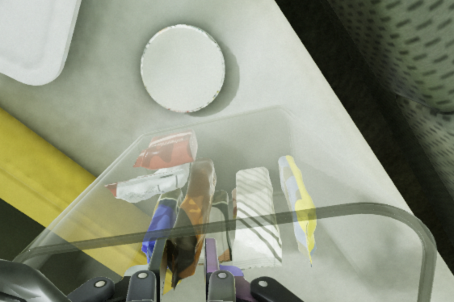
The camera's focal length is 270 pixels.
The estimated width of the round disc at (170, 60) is 6 centimetres.
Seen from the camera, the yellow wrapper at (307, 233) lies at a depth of 16 centimetres.
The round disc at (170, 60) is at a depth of 20 centimetres.
